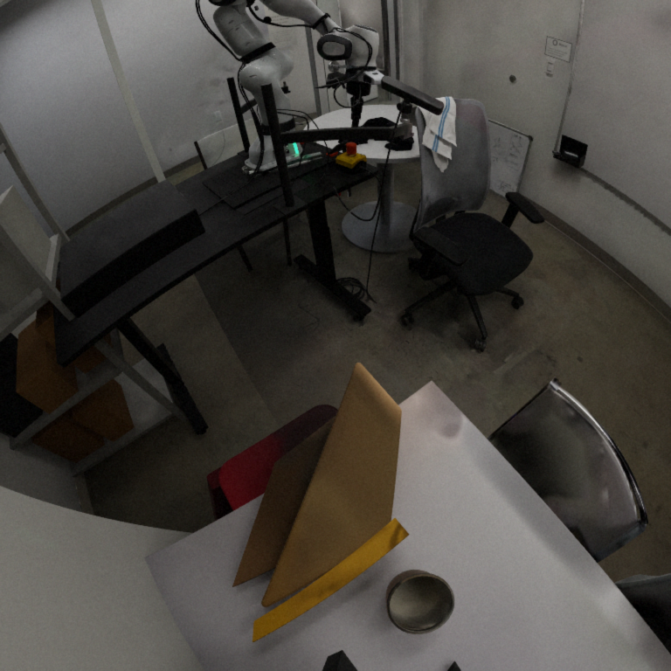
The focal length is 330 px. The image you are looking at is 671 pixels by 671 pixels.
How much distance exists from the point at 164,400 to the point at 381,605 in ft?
3.843

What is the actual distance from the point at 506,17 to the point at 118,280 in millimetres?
2653

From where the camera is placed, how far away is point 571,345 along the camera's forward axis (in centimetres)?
148.5

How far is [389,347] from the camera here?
1598mm

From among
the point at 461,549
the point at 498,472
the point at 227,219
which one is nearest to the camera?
the point at 461,549

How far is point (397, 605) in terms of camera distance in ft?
1.399

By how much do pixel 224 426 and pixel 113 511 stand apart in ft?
2.454

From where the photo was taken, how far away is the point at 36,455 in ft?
3.311

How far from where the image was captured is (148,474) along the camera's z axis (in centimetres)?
130.6

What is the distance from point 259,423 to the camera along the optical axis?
4.692ft

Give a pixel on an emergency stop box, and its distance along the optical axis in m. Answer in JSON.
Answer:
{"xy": [342, 160], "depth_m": 1.009}

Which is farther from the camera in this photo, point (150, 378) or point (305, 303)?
point (305, 303)

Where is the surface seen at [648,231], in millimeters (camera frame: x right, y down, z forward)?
(1976, -659, 1359)

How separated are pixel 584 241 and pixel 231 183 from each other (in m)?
2.318

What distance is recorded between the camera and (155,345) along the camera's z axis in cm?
174.4

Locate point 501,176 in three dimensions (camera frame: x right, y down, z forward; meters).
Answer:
(1.308, -1.254, 2.182)

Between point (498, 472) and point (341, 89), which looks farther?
point (341, 89)

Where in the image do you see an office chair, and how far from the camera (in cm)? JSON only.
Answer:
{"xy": [490, 257], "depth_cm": 134.7}

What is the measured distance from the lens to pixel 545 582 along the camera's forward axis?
40.9cm
